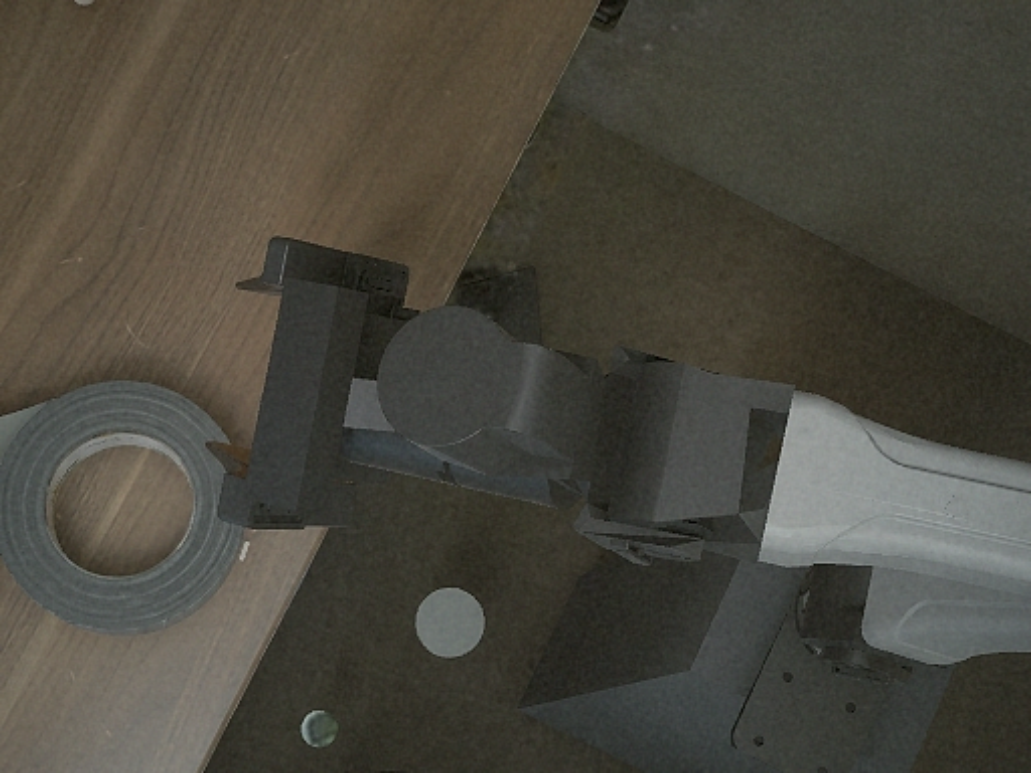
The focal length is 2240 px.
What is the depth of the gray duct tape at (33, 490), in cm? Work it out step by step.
Physical span ~ 13.8 cm
Edges: (122, 380), (122, 635)
Span in pixels = 635 - 380 = 255 px
Distance = focal length * physical span / span in pixels = 2240 * 13.8 / 255 = 121.2 cm
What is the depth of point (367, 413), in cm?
92.2
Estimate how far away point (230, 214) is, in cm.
129.4
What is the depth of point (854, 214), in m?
2.146
